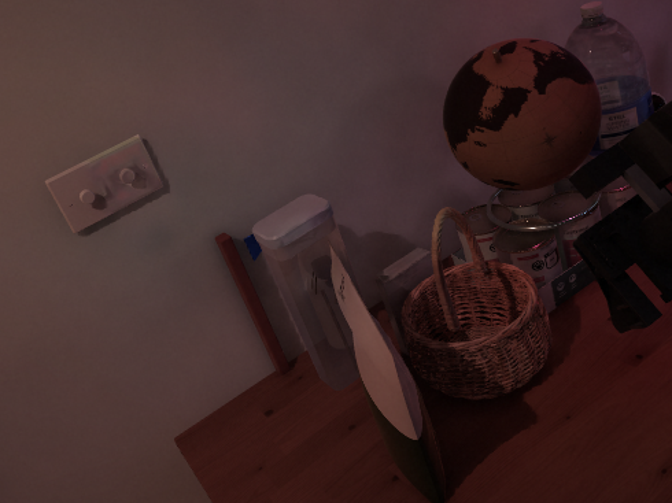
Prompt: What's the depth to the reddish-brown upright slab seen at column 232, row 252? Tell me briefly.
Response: The camera is 112.7 centimetres from the reddish-brown upright slab seen at column 232, row 252.

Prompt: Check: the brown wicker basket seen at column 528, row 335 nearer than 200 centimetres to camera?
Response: yes

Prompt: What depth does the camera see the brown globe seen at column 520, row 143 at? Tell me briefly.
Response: 104.1 centimetres.

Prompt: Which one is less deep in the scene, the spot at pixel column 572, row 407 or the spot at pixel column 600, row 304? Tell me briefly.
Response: I'd say the spot at pixel column 572, row 407.

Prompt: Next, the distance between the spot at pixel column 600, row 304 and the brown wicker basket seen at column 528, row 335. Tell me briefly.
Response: I'd say 20.8 centimetres.

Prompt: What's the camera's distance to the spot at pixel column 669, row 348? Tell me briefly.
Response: 102.9 centimetres.

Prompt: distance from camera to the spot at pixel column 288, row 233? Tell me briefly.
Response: Close to 102.0 centimetres.

